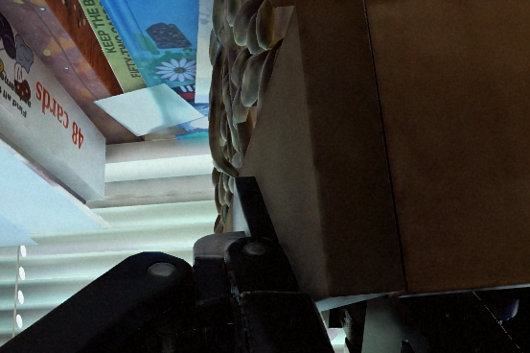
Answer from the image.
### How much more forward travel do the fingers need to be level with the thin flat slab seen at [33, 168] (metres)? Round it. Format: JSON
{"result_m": 0.20}

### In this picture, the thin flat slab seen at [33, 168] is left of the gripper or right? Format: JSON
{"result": "left"}

